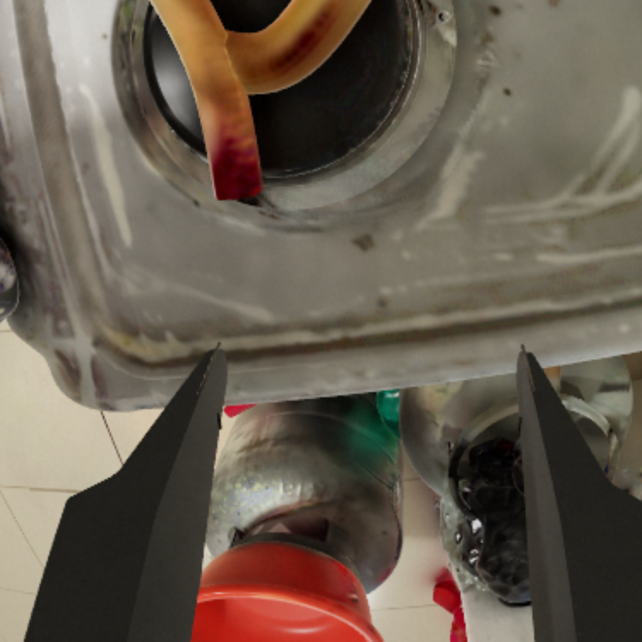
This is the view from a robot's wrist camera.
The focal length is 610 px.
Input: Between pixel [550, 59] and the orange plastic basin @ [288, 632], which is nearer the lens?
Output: pixel [550, 59]
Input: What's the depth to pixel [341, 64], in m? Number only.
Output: 0.180
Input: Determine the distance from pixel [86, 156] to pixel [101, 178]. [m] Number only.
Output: 0.012
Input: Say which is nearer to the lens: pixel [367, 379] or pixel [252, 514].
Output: pixel [367, 379]
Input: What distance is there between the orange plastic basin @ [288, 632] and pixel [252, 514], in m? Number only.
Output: 0.220
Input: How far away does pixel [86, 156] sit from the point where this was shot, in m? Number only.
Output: 0.235
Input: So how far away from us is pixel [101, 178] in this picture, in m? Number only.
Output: 0.238
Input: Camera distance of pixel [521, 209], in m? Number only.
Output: 0.221
